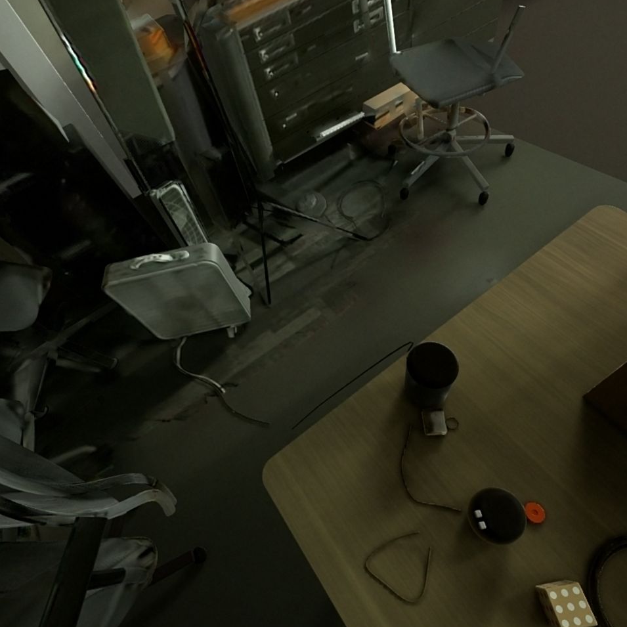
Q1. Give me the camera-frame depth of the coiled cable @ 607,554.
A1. About 667 millimetres

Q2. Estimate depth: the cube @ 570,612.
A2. About 603 millimetres

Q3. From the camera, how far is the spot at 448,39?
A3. About 1974 millimetres

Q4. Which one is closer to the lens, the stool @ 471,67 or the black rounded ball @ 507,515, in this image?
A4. The black rounded ball

